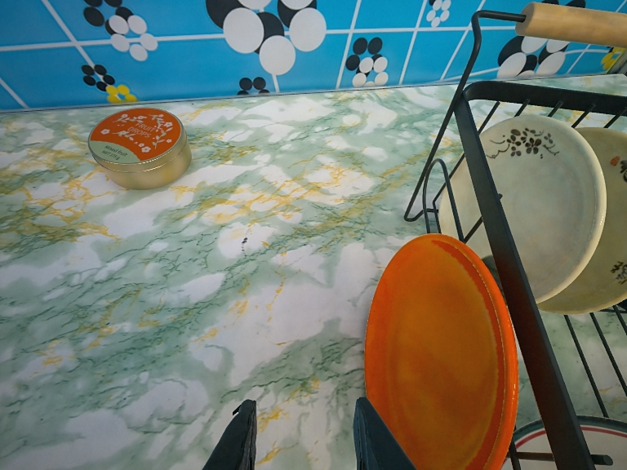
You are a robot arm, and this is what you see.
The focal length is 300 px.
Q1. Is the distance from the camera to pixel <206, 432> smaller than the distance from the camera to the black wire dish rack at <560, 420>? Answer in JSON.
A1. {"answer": false}

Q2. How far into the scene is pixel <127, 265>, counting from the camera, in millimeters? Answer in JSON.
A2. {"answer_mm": 287}

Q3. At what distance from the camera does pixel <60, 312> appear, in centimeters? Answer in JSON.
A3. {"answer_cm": 25.8}

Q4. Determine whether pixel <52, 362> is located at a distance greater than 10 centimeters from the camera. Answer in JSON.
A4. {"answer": true}

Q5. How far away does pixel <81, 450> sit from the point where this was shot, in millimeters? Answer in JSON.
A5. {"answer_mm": 208}

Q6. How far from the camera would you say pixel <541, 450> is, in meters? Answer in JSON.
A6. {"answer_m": 0.179}

